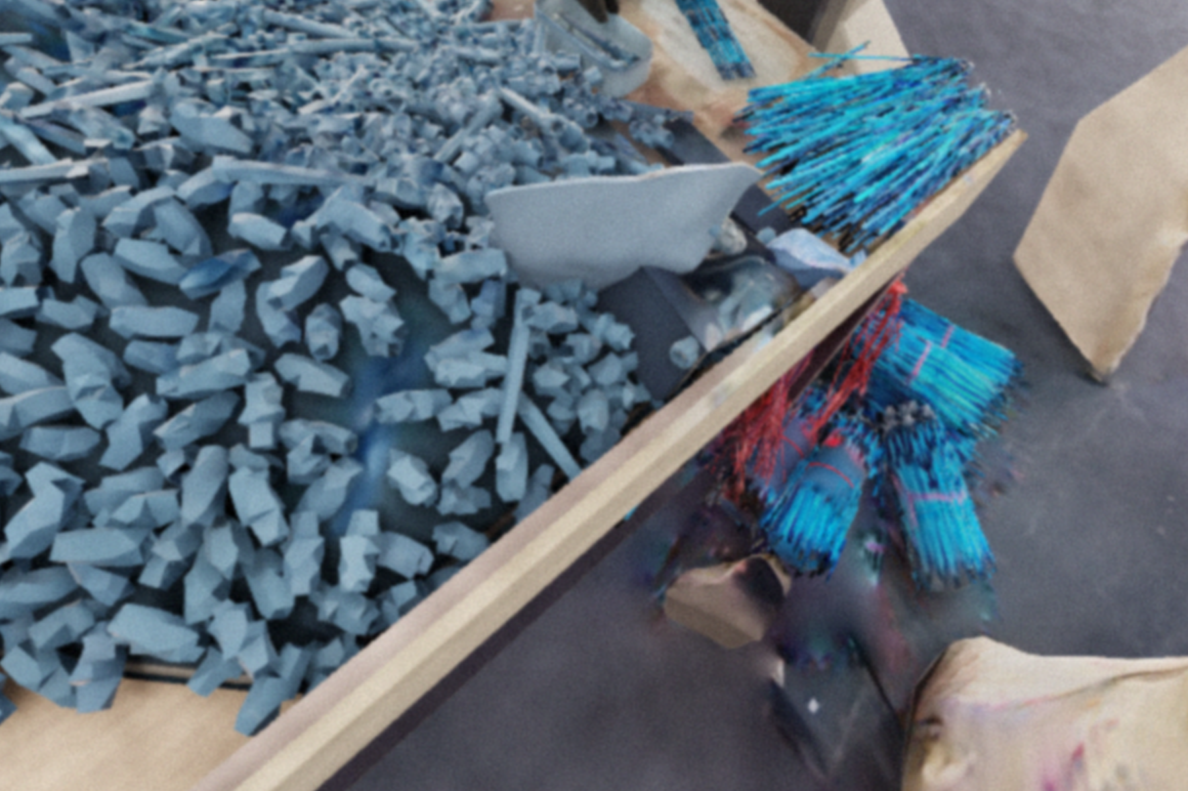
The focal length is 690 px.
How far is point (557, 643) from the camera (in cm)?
112.4
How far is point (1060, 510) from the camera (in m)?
1.454
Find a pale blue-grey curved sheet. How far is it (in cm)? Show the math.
Pixel: (626, 233)
Opposite edges: (498, 244), (728, 216)
Apparent size = sqrt((728 - 498)**2 + (244 - 216)**2) = 232 px
Real size ~ 15.0 cm
Depth = focal length * real size / apparent size = 690 * 15.0 / 232 = 44.6 cm
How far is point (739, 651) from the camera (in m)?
1.178
